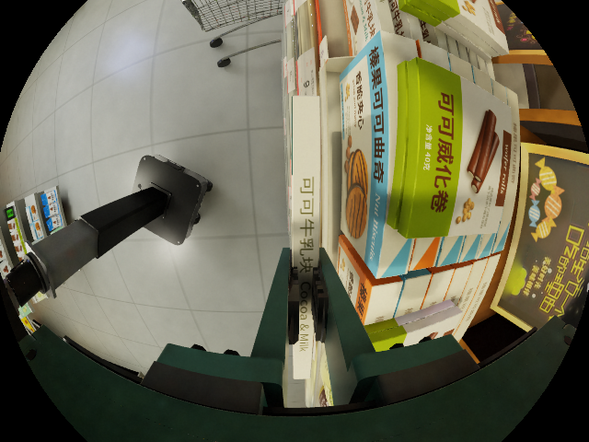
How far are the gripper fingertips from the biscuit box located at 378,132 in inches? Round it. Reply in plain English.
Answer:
4 inches, roughly.
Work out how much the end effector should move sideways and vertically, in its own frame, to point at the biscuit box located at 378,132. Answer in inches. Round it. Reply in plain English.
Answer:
Shift 2 inches right and 3 inches up.
